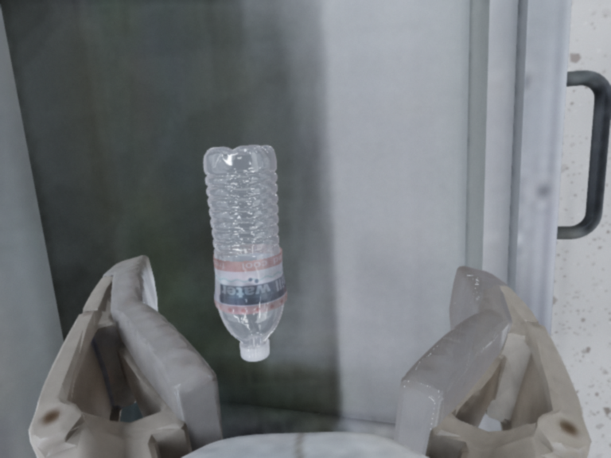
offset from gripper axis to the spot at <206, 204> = Move the gripper 4 inches left and 2 inches down.
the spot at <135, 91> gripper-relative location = Left: 7 inches, up: 2 inches, forward: 11 inches.
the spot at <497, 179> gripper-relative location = Right: 5 inches, up: 1 inch, forward: 3 inches.
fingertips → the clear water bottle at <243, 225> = 7 inches.
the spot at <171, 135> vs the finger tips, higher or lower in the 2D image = Higher.
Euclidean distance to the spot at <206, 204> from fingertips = 10 inches.
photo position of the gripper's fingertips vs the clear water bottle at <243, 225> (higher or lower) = Lower.
